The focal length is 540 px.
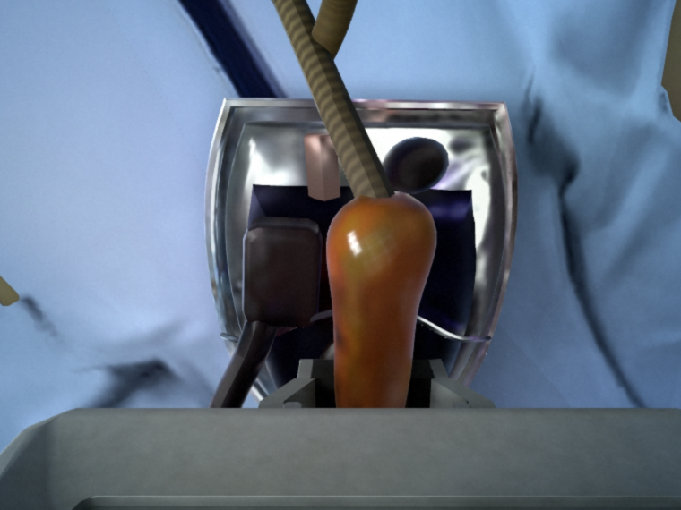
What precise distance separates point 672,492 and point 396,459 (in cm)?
6.4

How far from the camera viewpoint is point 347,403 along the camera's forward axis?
0.182 meters

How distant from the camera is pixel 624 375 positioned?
13.14 inches

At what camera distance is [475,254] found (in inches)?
9.97

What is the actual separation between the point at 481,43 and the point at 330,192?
0.118 m

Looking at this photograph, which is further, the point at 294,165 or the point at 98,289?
the point at 98,289

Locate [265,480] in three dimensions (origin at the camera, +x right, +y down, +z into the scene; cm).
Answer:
(-1.8, 5.4, 13.1)

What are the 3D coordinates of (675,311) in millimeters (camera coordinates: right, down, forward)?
(199, 34, 323)

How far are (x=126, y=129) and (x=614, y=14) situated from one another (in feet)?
0.838

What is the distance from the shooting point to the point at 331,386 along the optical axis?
19.4 centimetres

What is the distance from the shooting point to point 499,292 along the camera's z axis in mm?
276

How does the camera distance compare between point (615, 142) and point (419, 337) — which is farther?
point (615, 142)

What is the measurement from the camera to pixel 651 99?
0.287 m

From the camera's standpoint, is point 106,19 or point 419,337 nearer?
point 419,337

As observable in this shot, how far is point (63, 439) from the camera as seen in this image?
0.474ft

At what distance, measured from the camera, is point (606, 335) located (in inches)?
12.78

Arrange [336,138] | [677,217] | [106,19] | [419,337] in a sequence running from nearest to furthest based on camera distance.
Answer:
[336,138] → [419,337] → [106,19] → [677,217]

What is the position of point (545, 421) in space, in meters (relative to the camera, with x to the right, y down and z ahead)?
(0.058, 0.047, 0.153)

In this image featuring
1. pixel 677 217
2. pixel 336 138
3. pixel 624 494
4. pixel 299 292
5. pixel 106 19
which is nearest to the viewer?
pixel 624 494

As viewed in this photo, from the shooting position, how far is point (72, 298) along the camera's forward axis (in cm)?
31.2

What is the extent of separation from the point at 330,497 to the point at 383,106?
0.571 feet

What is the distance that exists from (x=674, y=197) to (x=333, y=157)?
0.654 ft

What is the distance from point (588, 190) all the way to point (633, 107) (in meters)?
0.048
